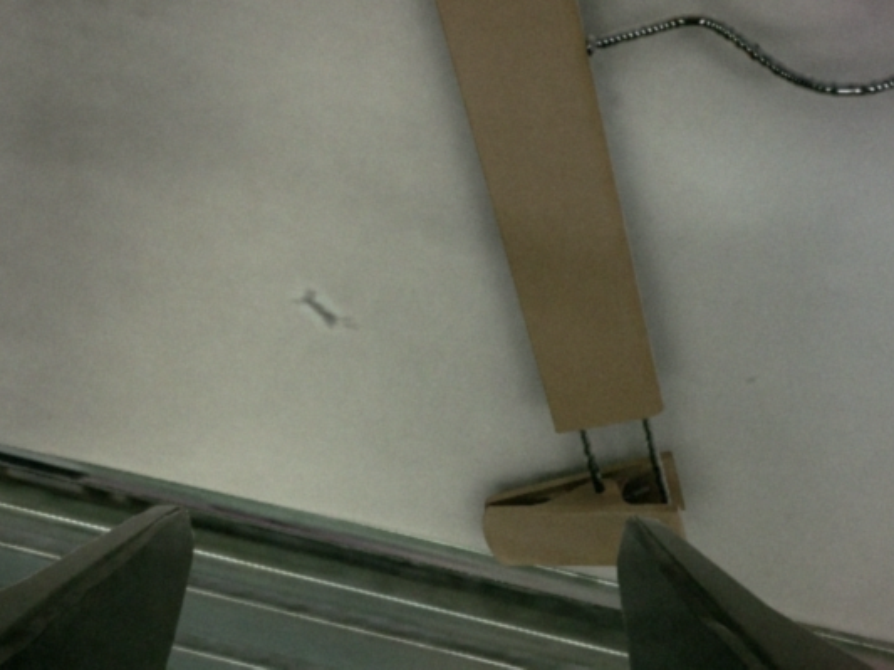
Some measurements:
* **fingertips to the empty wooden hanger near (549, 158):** 3.7 in
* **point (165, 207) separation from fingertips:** 5.0 in
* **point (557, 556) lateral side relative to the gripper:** right
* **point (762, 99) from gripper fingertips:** 5.2 in
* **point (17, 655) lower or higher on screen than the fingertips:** lower
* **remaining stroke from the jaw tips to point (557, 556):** 2.2 in
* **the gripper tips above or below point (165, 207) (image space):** below
